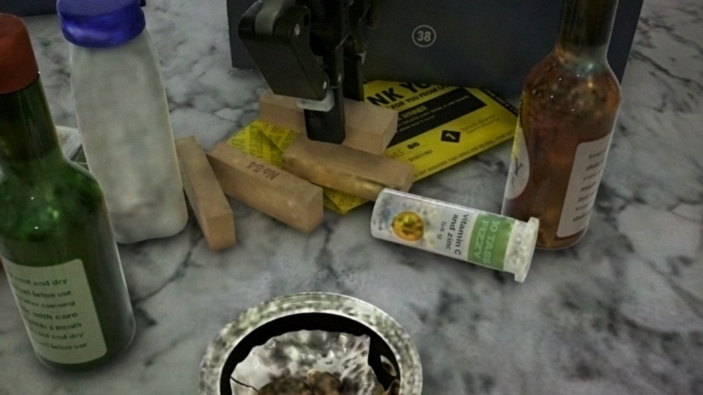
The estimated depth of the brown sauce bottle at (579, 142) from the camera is 423 mm.
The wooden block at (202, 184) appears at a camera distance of 476 mm.
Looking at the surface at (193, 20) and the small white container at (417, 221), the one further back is the surface at (193, 20).
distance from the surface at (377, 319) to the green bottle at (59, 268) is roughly 136 mm
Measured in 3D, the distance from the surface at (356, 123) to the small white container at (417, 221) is 64 mm.
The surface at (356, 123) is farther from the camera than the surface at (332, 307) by 104 mm.
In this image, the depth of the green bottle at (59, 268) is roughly 358 mm.
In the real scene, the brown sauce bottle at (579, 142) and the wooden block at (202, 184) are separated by 205 mm, point to point.
